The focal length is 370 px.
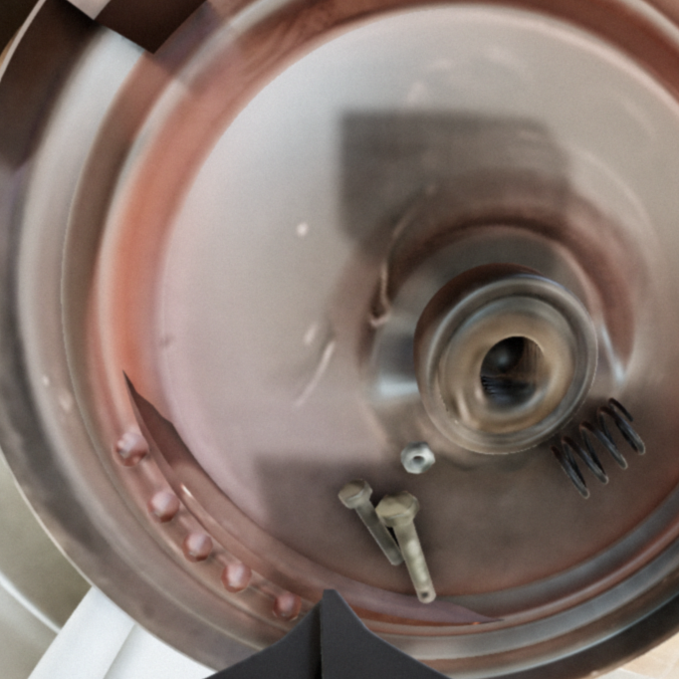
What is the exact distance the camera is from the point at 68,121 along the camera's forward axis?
0.163ft

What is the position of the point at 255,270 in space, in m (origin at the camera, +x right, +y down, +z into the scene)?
(-0.018, -0.015, 0.077)

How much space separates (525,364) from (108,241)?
0.10m

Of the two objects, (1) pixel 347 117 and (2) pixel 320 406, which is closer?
(1) pixel 347 117

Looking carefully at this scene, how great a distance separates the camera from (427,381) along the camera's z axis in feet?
0.25

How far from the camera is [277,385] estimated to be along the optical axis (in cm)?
8.5

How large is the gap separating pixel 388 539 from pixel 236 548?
43 millimetres

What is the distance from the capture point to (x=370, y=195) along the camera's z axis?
70 mm

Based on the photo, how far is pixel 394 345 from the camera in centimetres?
8.7

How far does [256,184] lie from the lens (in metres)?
0.07

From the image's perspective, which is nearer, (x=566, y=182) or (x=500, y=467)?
(x=566, y=182)

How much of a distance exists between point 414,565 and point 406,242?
85mm

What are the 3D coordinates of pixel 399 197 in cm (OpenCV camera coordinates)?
(1.2, -2.9, 7.0)

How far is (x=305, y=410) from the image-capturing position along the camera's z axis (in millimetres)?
87

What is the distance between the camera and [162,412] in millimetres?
85

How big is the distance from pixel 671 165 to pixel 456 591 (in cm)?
13.9

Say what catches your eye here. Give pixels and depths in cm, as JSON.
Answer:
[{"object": "screw", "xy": [351, 499], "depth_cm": 8.4}, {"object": "black coil spring", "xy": [635, 440], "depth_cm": 6.2}, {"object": "small nut", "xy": [411, 467], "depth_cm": 8.4}, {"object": "bolt", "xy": [403, 504], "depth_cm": 8.5}]
